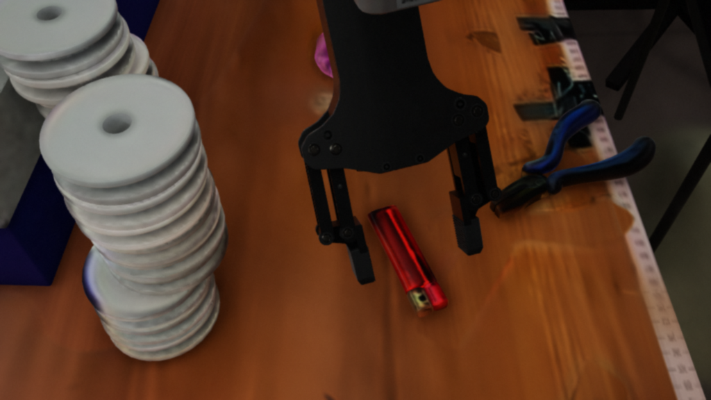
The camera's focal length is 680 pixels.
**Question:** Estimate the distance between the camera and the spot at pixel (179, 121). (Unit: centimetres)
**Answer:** The spot at pixel (179, 121) sits about 30.3 centimetres away.

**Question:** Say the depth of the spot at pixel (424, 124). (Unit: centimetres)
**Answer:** Looks like 31.6 centimetres.

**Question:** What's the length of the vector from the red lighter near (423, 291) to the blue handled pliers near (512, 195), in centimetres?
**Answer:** Approximately 9.7 centimetres.

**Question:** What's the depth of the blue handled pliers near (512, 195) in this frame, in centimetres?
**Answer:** It's roughly 45.2 centimetres from the lens.

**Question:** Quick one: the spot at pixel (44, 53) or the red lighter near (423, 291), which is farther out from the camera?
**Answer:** The red lighter near (423, 291), it's more distant.

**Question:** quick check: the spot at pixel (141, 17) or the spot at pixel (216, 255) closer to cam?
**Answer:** The spot at pixel (216, 255) is in front.

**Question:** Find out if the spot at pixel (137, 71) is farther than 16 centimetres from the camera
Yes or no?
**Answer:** yes

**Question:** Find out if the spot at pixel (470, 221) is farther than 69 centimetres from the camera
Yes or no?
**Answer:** no

